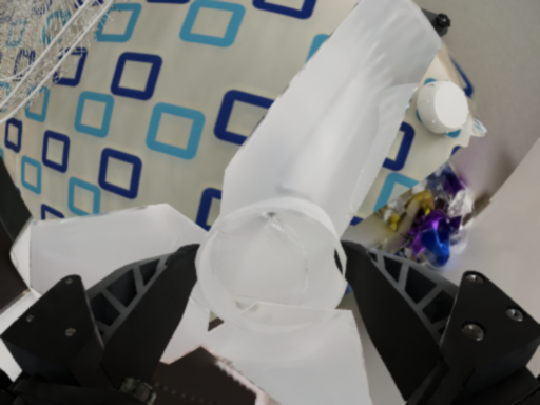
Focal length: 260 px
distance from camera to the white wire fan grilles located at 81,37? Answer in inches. Roughly 5.1 inches.
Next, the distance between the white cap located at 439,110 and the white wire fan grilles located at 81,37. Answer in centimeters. Roughly 28.0 centimeters.
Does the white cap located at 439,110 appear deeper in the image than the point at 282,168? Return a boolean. True
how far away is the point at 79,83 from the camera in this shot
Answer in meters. Roughly 0.196 meters.
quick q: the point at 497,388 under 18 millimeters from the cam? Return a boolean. False
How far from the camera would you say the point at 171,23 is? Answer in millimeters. Roughly 179 millimeters.
